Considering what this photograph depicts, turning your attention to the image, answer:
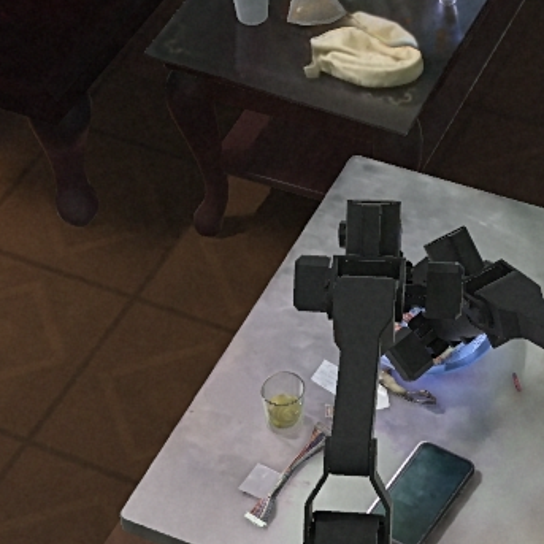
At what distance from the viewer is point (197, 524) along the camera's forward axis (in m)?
2.177

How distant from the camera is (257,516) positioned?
2175mm

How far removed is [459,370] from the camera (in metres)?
2.325

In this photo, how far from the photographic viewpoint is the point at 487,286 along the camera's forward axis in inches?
81.70

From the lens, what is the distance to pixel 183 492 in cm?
221.2

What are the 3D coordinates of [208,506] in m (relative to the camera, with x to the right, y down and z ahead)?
(-0.079, 0.292, 2.194)

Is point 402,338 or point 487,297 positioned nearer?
point 487,297

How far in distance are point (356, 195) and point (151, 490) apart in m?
0.587

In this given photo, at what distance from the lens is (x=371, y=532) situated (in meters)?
1.670

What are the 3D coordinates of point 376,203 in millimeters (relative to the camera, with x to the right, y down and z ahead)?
(109, -71, 1848)

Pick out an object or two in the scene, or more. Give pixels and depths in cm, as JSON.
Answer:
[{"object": "smartphone", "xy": [433, 465], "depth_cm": 220.3}, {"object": "clear glass", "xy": [283, 390], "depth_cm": 227.4}]

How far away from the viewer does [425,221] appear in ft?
8.274

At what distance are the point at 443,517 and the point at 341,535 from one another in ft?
1.685

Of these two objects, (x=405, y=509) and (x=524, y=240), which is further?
(x=524, y=240)

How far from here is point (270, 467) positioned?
87.87 inches

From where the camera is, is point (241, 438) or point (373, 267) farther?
point (241, 438)

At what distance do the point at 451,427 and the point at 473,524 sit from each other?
6.05 inches

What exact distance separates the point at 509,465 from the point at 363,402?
559mm
